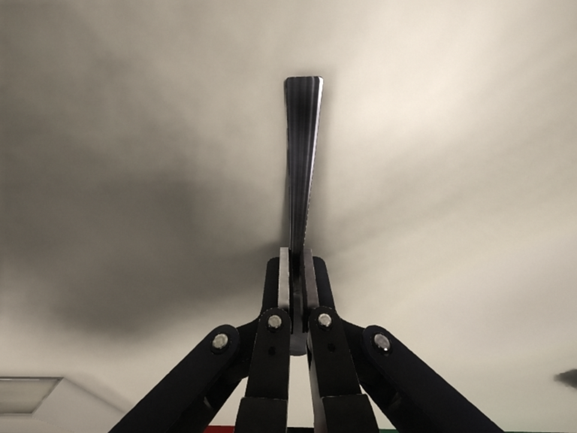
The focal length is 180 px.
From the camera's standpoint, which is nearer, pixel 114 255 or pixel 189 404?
pixel 189 404

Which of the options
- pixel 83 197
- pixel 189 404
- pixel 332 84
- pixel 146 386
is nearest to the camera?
pixel 189 404

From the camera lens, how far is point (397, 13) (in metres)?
0.061

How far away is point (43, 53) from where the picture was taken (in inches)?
2.67

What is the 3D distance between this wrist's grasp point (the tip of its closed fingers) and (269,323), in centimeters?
4.8

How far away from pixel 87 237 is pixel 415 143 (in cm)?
19.2

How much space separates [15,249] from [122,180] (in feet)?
0.353

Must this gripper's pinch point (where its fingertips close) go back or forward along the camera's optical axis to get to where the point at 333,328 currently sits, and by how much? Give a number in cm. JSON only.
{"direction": "back", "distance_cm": 4.4}

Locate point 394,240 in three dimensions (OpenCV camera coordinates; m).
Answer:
(0.065, 0.015, 0.112)

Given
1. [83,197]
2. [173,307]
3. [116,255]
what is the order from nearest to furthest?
[83,197] → [116,255] → [173,307]

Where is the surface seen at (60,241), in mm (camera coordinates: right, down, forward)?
(-146, 16, 116)

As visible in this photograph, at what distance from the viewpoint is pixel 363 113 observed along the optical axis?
0.252 feet

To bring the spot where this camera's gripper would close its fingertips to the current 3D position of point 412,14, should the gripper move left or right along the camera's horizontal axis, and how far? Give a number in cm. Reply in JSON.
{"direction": "right", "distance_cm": 3.8}

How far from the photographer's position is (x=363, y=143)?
0.272ft

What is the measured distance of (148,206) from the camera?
0.334 ft

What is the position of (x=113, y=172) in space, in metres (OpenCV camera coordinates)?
(-0.088, -0.022, 0.092)

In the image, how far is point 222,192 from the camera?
0.097m

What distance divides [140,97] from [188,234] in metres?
0.071

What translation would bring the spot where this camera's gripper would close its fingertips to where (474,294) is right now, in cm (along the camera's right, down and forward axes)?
(13.7, 3.3, 2.8)

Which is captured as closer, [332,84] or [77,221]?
[332,84]

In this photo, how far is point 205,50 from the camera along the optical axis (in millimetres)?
67

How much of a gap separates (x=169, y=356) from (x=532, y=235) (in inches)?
12.92

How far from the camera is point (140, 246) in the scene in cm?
11.8

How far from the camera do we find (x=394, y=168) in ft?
0.291

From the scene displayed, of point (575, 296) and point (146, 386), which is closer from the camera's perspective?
point (575, 296)

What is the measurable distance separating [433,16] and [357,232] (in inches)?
3.59

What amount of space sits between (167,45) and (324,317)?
116 mm
